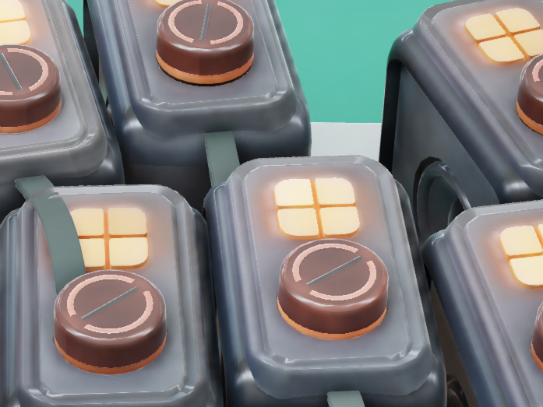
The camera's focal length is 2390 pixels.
From the spot at (424, 201), how far is the spot at (455, 170) in cm? Answer in a sentence. Answer: Going straight from the spot at (424, 201) to the spot at (455, 170) covers 3.2 cm.
how far between the spot at (76, 186) and the spot at (65, 250)
Give it in cm. Answer in a sentence. Answer: The spot at (65, 250) lies at a distance from the spot at (76, 186) of about 2.8 cm.
How far does the camera sit from the spot at (455, 170) in cm? Answer in a sentence. Answer: In camera coordinates, the spot at (455, 170) has a depth of 66.4 cm.
What's the as-the-crow-flies distance from the spot at (205, 303) to the spot at (392, 292) in cm? Answer in a sentence. Answer: Taking depth into account, the spot at (205, 303) and the spot at (392, 292) are 4.6 cm apart.
How far into the scene is the spot at (76, 186), counting from the camera in cm? Tell me briefly. Answer: The spot at (76, 186) sits 61.1 cm from the camera.
What depth does the camera see the spot at (392, 292) at in cm? Answer in a sentence. Answer: The distance from the camera to the spot at (392, 292) is 58.5 cm.
Tell me which of the spot at (205, 303) and the spot at (424, 201) is more distant from the lens. Answer in a sentence. Answer: Out of the spot at (205, 303) and the spot at (424, 201), the one further from the camera is the spot at (424, 201).
How much distance separates the camera from the spot at (65, 250) in cm? Answer in a sentence. Answer: In camera coordinates, the spot at (65, 250) has a depth of 58.7 cm.
